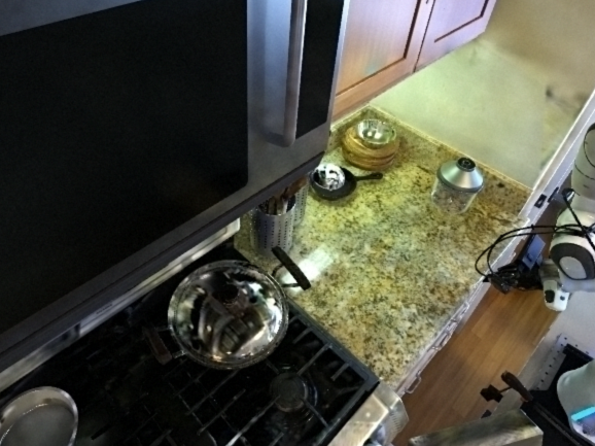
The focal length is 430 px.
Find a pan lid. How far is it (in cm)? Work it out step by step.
Location: (208, 309)
Edge pixels: (168, 314), (287, 314)
Span in the image = 287 − 168 = 119 px
True span ≈ 27.1 cm
Depth = focal length × true span / span in the image = 430 × 27.1 / 119 = 97.9 cm
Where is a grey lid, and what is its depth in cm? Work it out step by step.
Location: (451, 176)
Edge pixels: (460, 157), (460, 192)
Span in the image = 192 − 157 = 35 px
True span ≈ 11.0 cm
Depth = focal length × true span / span in the image = 430 × 11.0 / 35 = 135.1 cm
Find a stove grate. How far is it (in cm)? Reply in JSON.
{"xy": [296, 314], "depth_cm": 106.0}
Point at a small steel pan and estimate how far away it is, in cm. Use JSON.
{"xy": [41, 427], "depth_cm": 85.0}
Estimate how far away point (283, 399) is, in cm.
94.0
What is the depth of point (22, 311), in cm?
43.8
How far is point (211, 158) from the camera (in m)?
0.525
